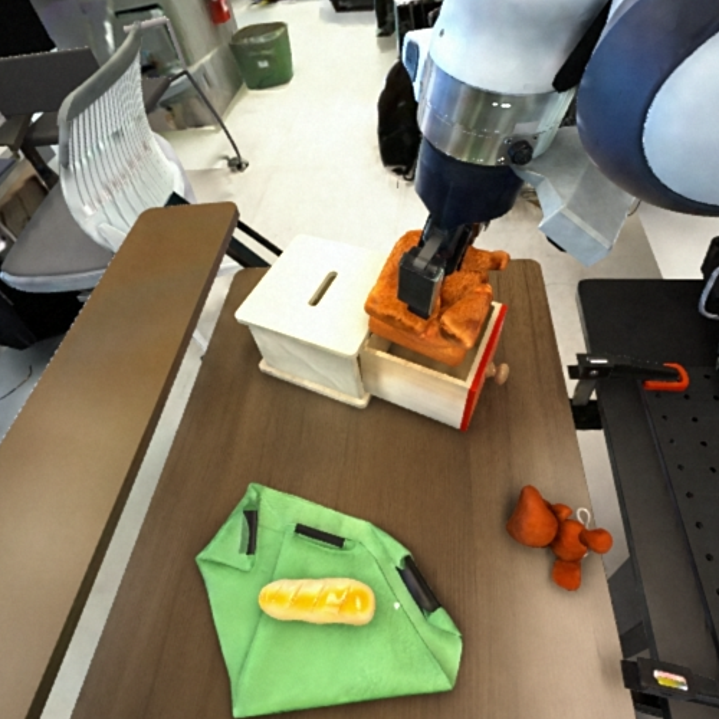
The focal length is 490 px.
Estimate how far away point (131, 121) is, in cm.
115.4
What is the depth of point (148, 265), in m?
0.607
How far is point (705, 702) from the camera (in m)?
0.331
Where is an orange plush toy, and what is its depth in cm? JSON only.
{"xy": [547, 519], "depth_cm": 41.4}
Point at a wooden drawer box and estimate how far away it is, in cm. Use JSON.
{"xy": [322, 301], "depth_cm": 53.3}
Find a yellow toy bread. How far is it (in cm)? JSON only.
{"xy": [278, 600], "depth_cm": 41.2}
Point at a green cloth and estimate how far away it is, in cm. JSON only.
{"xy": [282, 666], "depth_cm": 39.9}
